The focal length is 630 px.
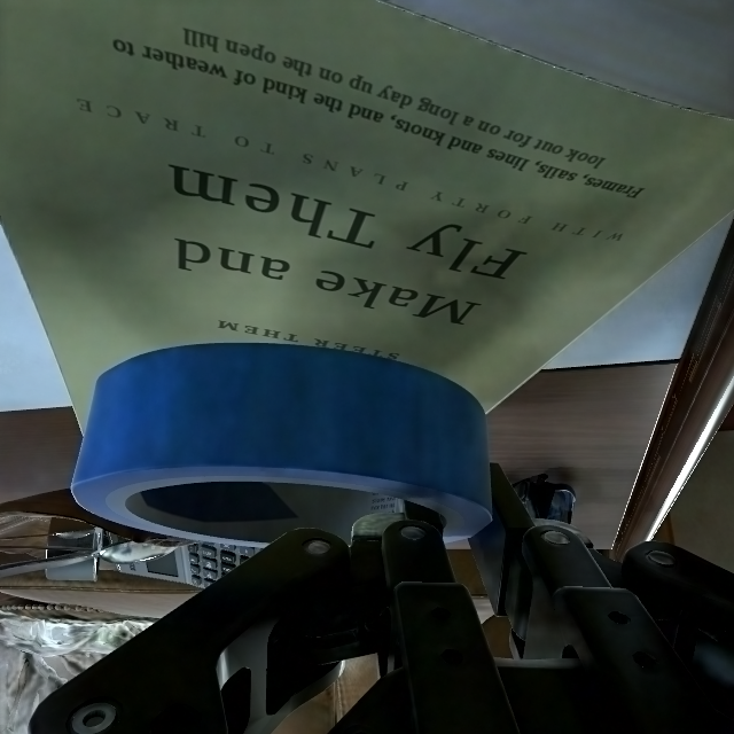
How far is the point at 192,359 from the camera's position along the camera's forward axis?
0.387 feet

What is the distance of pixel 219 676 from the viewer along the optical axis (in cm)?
8.9

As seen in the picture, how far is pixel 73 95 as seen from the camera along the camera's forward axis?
0.096m

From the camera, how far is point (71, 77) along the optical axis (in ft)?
0.304

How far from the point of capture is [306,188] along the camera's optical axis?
4.42 inches

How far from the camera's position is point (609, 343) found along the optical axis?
0.230 meters

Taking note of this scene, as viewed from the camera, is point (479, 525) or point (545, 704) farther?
point (479, 525)

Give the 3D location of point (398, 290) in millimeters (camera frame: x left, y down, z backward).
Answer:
(-7, -17, -140)

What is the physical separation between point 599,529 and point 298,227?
46.4 centimetres

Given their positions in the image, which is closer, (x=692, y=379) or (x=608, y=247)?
(x=608, y=247)

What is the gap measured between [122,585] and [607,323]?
1.236 m

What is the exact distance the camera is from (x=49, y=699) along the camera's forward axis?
78mm

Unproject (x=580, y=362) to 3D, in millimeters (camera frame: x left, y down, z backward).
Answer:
(-84, -2, -245)

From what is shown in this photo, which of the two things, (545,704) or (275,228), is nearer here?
(545,704)

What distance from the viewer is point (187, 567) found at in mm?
460

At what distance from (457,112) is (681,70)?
0.034m
